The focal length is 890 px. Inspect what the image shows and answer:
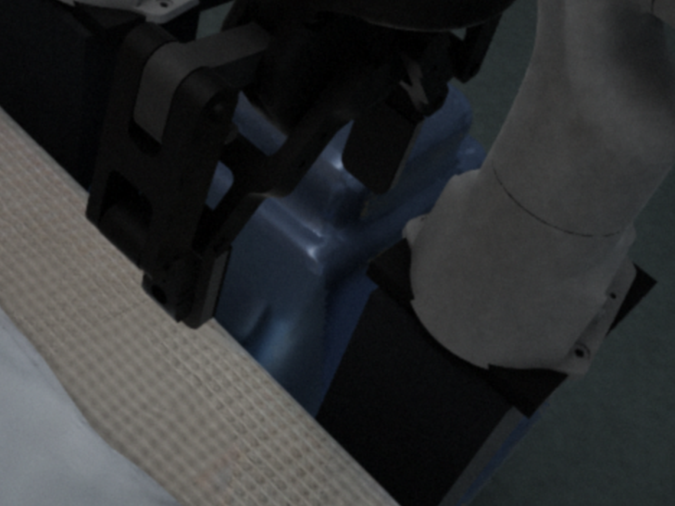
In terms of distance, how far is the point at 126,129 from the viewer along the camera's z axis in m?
0.199

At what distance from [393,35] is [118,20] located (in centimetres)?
64.4

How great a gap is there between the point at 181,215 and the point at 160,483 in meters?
0.387

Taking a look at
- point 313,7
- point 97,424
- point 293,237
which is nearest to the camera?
point 313,7

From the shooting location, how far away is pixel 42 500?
52.9 cm

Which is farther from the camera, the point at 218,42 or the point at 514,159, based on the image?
the point at 514,159

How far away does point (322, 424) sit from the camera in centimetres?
84.1

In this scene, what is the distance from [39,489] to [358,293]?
0.401 m

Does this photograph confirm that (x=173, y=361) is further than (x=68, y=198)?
No

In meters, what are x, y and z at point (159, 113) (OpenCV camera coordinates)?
(-0.038, -0.030, 0.190)

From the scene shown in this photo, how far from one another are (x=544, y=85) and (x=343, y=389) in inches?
14.13

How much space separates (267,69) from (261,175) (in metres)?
0.031

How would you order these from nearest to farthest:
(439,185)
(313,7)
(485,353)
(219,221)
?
(313,7) → (219,221) → (485,353) → (439,185)

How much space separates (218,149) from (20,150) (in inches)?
21.96

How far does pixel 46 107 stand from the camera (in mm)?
927

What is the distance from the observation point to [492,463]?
117.7cm

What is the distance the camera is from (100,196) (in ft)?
0.706

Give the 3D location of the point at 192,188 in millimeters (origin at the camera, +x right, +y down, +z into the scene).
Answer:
(-32, -15, 202)

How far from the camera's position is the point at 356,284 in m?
0.848

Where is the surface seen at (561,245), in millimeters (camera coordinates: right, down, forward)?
(149, -5, 587)

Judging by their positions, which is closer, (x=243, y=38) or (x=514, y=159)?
(x=243, y=38)

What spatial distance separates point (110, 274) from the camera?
2.134ft

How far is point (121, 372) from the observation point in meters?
0.601
